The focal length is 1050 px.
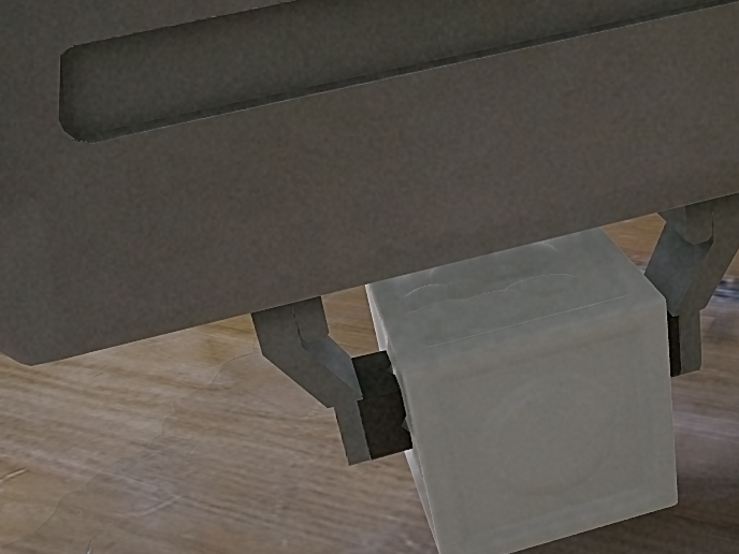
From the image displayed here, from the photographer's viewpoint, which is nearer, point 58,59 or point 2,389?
point 58,59

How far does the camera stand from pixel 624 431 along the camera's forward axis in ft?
0.705

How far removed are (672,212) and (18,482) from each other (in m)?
0.225

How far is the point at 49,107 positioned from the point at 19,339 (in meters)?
0.043

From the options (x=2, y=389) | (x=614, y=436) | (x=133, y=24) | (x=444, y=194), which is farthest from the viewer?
(x=2, y=389)

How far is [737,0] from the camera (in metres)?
0.186

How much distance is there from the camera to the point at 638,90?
0.190 m

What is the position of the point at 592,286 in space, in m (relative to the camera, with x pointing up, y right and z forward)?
(-0.002, 0.046, 0.213)

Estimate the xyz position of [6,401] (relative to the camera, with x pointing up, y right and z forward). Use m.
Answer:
(-0.044, -0.128, 0.387)

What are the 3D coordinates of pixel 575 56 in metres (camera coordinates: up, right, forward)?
(0.039, 0.036, 0.185)

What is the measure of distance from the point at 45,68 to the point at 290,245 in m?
0.049

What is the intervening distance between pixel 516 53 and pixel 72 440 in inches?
9.08

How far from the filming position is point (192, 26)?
17.6cm

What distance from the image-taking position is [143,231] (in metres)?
0.186

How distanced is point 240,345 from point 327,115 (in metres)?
0.220

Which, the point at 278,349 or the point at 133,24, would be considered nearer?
the point at 133,24

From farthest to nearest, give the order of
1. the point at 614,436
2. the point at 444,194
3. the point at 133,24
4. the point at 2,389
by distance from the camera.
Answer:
the point at 2,389
the point at 614,436
the point at 444,194
the point at 133,24

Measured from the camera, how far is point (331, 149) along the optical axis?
0.609 feet

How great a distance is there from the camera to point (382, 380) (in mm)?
224

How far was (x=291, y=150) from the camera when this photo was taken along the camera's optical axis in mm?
184

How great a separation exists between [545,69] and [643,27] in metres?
0.019

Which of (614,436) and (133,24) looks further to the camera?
(614,436)

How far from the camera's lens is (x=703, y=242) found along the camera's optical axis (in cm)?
21.5
